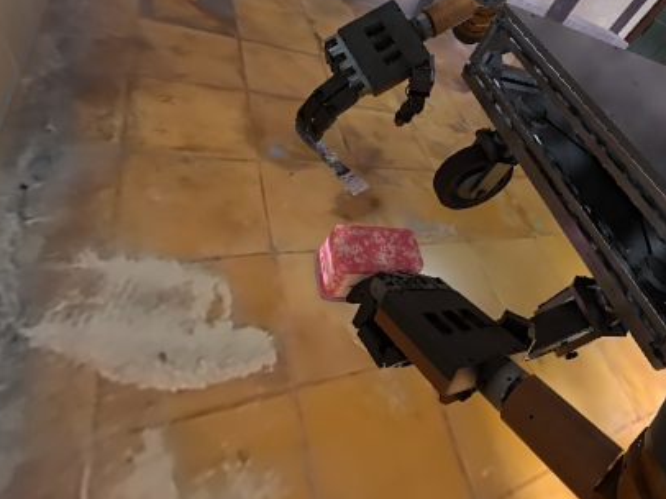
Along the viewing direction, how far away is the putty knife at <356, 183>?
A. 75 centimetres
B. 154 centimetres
A

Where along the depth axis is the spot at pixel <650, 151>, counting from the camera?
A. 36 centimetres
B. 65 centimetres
A

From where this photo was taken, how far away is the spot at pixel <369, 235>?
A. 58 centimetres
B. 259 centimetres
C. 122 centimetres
A

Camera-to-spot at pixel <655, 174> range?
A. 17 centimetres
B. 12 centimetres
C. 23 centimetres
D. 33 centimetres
D

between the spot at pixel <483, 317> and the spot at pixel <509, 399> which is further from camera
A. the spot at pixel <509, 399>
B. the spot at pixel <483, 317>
B

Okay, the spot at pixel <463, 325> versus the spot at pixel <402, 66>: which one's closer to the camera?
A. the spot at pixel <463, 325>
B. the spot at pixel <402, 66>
A

